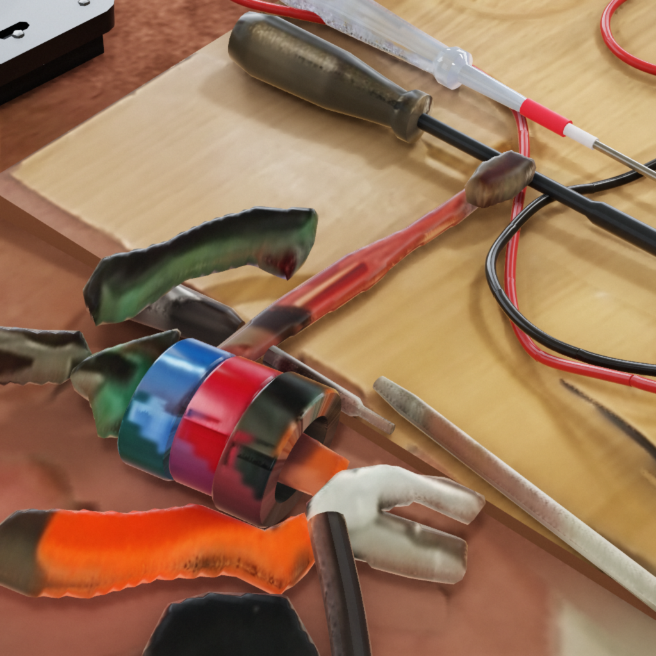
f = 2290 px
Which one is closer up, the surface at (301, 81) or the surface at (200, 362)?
The surface at (200, 362).
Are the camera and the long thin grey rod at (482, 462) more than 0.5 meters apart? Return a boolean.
True
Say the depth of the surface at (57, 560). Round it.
0.69 meters.
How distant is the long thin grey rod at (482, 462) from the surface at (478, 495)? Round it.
0.03 meters.
